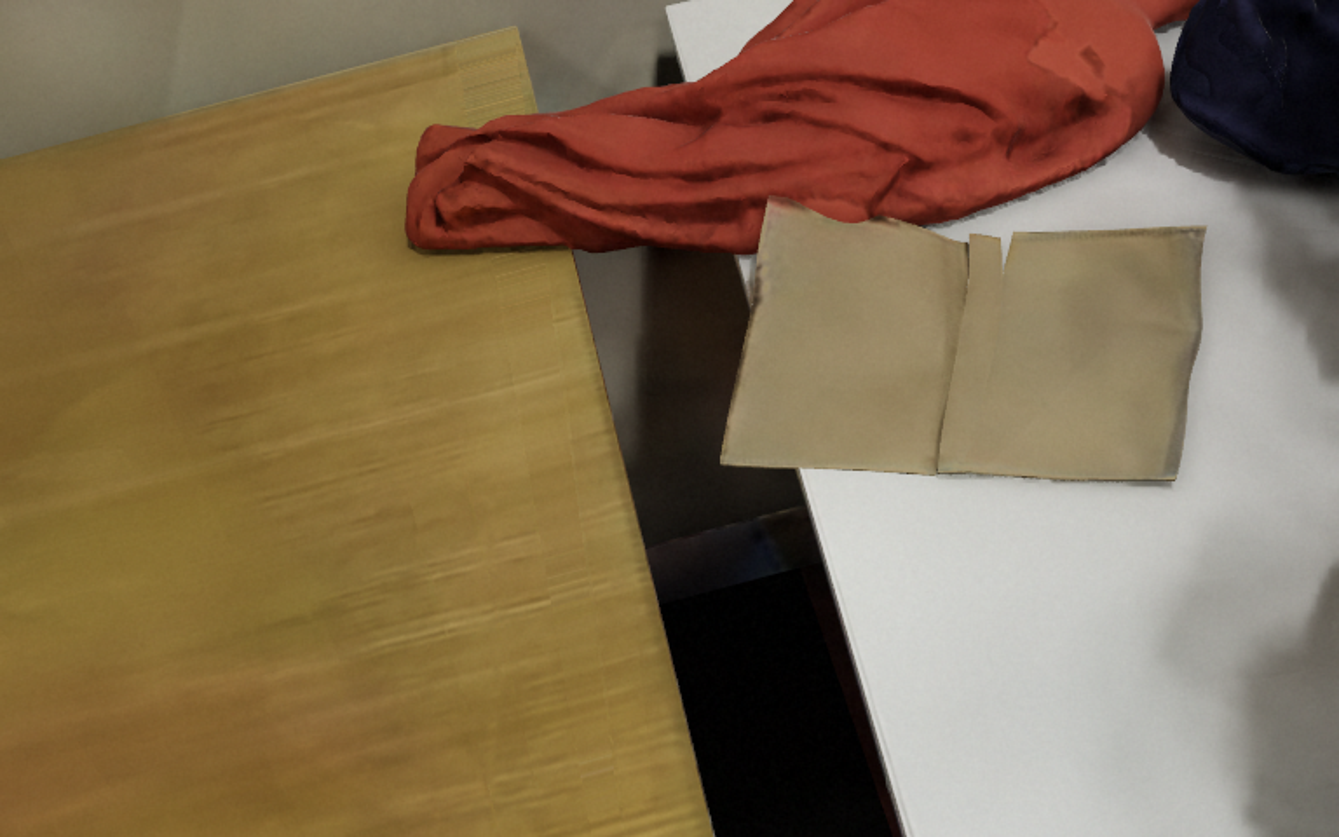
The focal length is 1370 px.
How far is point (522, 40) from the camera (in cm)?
102.1
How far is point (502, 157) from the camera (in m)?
0.784
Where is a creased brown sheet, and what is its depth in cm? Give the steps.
Position in the image: (1017, 394)
Edges: (746, 330), (1194, 361)
Span in the image = sqrt((1194 - 746)^2 + (361 - 330)^2) = 449 px
Actual span: about 22.3 cm
Distance from the camera = focal length * actual span / span in the image = 1370 * 22.3 / 449 = 68.0 cm
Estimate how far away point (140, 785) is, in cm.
60.4
